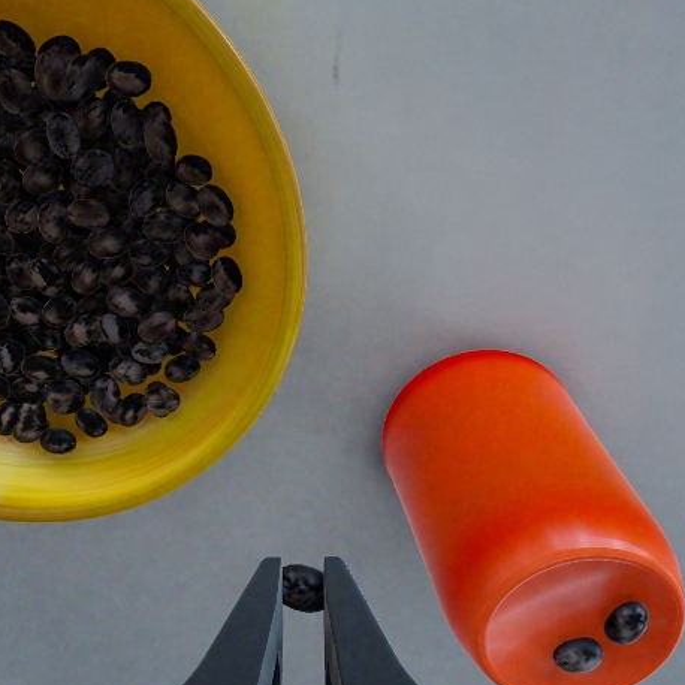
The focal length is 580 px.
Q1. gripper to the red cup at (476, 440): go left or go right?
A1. right

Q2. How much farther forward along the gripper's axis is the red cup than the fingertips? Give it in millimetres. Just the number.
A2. 59

